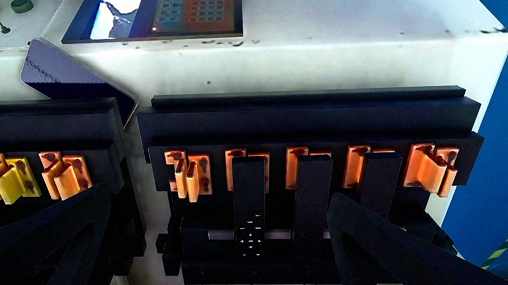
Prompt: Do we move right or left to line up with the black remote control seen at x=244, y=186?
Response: right

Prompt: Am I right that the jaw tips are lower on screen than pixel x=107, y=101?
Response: yes

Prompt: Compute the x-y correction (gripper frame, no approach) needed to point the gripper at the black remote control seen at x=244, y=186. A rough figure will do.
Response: 2 cm right, 12 cm down

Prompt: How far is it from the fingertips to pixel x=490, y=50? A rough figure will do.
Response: about 44 cm

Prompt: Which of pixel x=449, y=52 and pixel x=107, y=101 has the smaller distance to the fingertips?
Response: pixel x=107, y=101

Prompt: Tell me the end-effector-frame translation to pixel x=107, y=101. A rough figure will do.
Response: 15 cm left, 5 cm down, 24 cm forward

